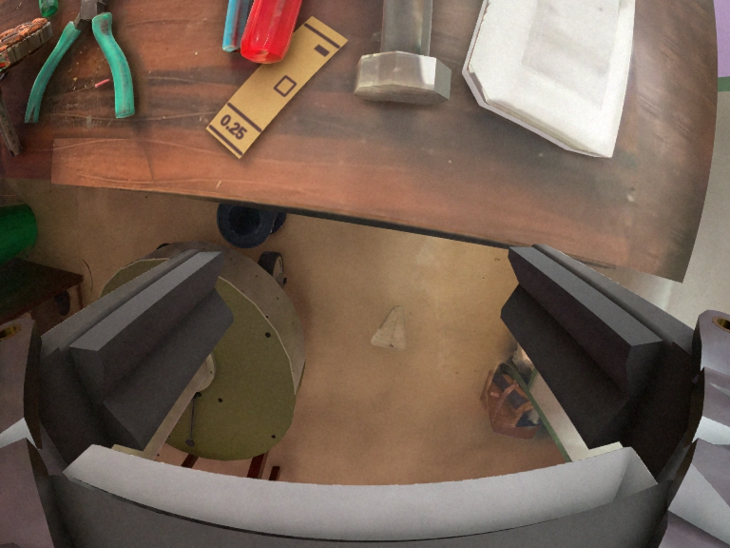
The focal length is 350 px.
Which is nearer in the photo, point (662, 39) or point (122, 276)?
point (662, 39)

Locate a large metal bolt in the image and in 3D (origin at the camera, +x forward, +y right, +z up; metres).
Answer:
(377, 73), at (0.151, 0.006, 0.098)

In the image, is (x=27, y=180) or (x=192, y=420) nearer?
(x=192, y=420)

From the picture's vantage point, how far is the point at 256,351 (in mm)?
707

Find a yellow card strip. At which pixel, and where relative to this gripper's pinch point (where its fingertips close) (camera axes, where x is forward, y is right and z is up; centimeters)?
[311,45], offset (7.1, -3.3, 13.8)

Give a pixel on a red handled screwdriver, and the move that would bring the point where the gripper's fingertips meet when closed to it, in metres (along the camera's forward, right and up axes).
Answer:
[275, 35], offset (0.048, -0.050, 0.130)

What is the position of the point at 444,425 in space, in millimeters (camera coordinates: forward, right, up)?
(1224, 304, -581)

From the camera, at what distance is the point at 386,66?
0.483ft

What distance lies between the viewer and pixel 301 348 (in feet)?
2.752

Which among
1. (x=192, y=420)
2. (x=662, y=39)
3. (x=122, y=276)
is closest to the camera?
(x=662, y=39)

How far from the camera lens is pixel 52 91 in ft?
0.583

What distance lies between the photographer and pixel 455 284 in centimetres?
104.2

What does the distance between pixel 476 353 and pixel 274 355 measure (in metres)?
0.711

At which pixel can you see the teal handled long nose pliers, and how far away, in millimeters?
[105,32], 156 millimeters

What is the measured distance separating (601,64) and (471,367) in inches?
43.34

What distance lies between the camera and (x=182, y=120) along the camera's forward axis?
0.638ft

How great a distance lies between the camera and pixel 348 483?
1.337 m

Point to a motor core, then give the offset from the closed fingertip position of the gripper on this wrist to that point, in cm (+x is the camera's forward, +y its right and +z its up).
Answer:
(50, 35), offset (3.6, -24.5, 18.3)

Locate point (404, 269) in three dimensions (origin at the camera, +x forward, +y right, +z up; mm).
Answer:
(1026, 117, 13)

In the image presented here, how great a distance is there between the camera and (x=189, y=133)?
0.648 feet

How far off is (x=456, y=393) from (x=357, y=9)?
1.210m

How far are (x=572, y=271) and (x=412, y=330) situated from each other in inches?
41.04
